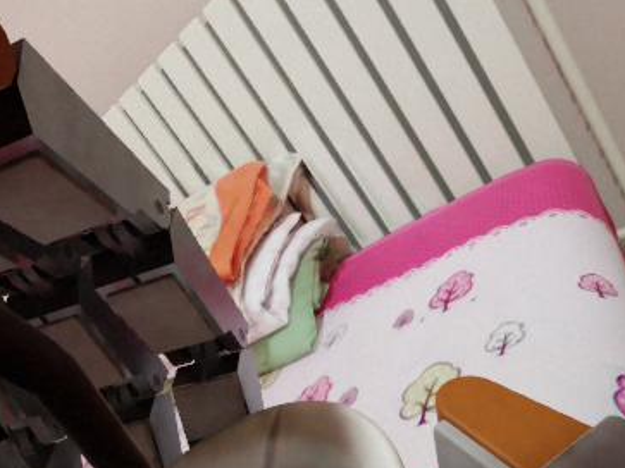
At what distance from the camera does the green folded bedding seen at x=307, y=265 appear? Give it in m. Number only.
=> 0.980
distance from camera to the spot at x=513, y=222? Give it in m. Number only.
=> 0.801
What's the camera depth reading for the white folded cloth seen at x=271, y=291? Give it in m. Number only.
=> 0.878
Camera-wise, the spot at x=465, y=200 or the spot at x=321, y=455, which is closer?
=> spot at x=321, y=455
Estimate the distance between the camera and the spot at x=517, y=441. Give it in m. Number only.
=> 0.102
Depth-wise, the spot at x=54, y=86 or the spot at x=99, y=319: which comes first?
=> spot at x=54, y=86
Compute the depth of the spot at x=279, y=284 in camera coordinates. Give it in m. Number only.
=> 0.897
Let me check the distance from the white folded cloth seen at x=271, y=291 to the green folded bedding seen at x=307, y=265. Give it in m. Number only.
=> 0.126
